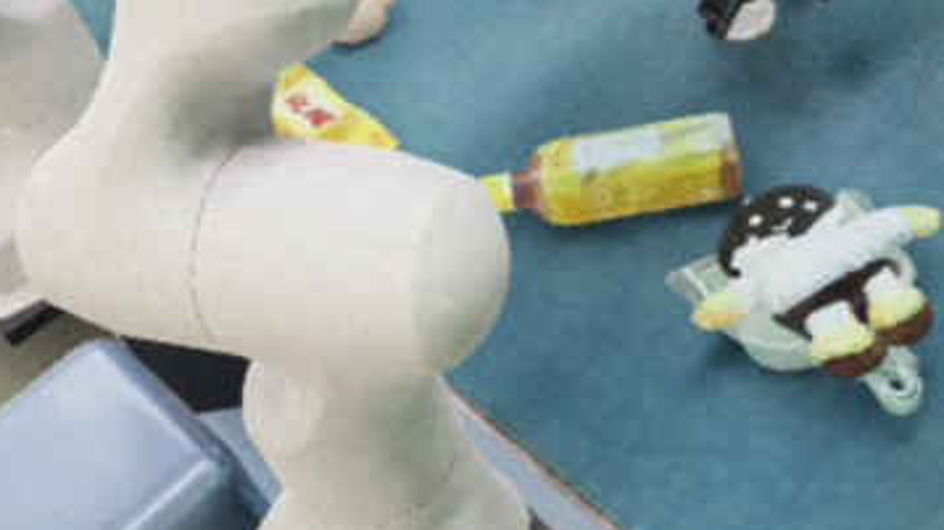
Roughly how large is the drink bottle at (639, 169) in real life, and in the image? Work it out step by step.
Actual span: about 18.4 cm
Edges: (511, 190), (738, 153)
Span in the image = sqrt((738 - 511)^2 + (190 - 153)^2) = 230 px
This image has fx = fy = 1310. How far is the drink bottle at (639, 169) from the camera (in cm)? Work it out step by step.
Distance from the camera = focal length * actual span / span in the image = 1310 * 18.4 / 230 = 104.8 cm
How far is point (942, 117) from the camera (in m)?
1.086
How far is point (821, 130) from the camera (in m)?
1.100
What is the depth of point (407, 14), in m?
1.300
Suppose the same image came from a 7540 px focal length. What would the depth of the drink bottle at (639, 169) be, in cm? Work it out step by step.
Distance from the camera = focal length * actual span / span in the image = 7540 * 18.4 / 230 = 603.2 cm
